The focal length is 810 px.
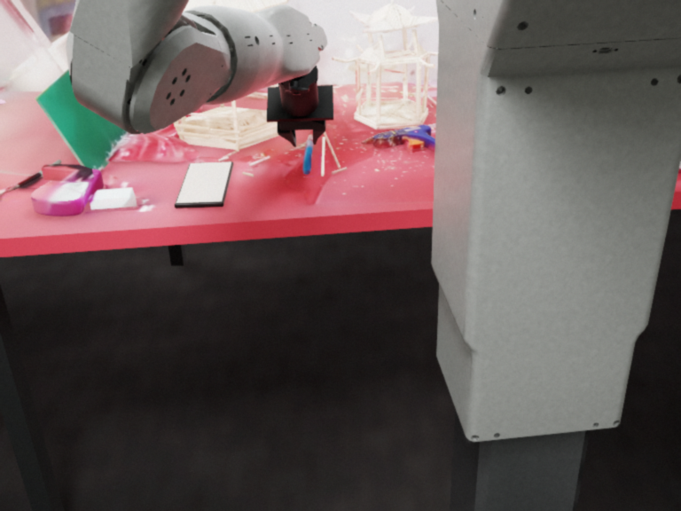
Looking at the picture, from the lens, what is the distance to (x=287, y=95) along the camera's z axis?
1.195 metres

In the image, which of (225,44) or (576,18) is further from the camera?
(225,44)

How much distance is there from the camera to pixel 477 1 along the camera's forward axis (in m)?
0.624

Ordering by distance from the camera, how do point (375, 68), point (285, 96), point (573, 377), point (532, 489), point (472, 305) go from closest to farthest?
point (472, 305)
point (573, 377)
point (532, 489)
point (285, 96)
point (375, 68)

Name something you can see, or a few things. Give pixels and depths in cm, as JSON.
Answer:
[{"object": "white rectangular block", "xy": [115, 197], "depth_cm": 121.4}, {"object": "magenta white rounded block", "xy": [65, 189], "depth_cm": 121.6}, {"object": "blue glue gun", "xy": [409, 139], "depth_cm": 139.3}, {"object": "smartphone", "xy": [204, 176], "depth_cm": 129.1}, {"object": "small beige stick tower", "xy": [398, 20], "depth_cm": 139.4}]

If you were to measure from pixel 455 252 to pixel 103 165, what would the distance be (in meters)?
0.786

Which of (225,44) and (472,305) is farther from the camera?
(225,44)

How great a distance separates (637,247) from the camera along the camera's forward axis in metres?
0.731

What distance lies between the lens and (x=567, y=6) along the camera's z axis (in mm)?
564

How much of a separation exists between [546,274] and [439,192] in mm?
145

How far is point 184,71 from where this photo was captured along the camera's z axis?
2.419ft

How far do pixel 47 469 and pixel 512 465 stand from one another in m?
0.997

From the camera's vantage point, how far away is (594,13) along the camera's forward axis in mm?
575

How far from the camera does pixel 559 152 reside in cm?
67.4

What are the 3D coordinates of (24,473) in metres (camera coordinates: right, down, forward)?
(-0.587, 0.404, 1.497)

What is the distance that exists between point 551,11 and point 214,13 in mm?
397

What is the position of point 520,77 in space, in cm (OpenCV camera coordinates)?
(14.2, -14.1, 63.8)

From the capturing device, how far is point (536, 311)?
0.754 meters
